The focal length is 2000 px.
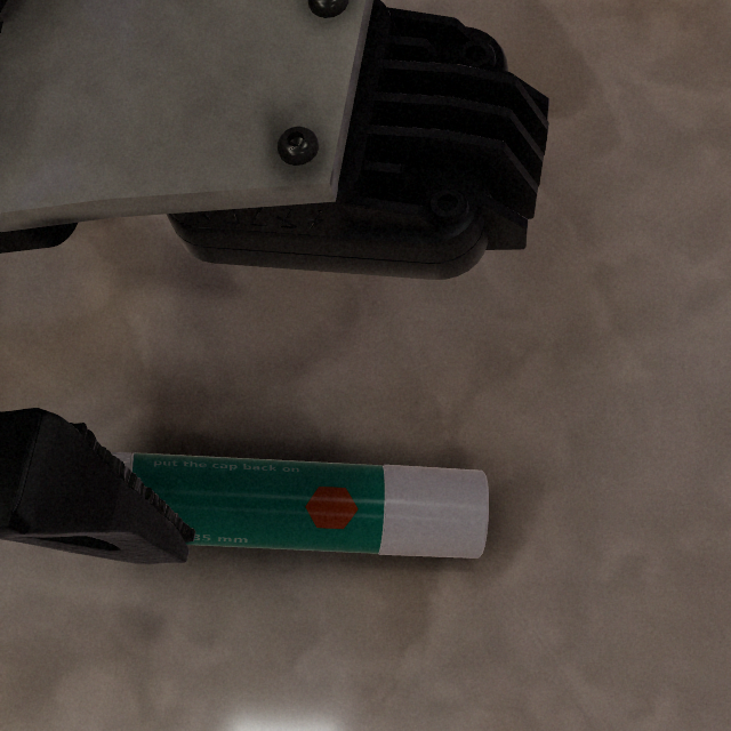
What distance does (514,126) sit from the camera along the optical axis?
28.1cm

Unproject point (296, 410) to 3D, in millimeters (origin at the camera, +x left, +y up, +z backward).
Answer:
(15, -10, -445)

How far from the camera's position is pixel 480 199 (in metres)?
0.282

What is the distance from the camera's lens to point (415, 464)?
0.444 m

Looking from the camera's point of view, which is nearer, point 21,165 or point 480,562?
point 21,165

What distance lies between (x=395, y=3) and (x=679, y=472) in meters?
0.131

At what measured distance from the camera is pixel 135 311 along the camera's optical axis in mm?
448

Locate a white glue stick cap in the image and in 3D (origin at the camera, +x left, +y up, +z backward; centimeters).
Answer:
(426,517), at (-1.3, -3.2, -42.0)

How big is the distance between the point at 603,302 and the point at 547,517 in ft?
0.176

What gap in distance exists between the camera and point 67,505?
319mm

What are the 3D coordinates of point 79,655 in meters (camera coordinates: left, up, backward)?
(0.061, -0.061, -0.422)

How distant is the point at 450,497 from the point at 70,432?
0.124 metres

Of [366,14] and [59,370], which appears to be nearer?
[366,14]

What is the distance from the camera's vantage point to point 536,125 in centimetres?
29.0

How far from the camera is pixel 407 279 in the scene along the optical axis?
45.7 centimetres

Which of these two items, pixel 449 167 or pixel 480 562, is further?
pixel 480 562

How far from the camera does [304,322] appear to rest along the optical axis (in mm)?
451

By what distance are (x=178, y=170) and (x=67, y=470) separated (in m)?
0.065
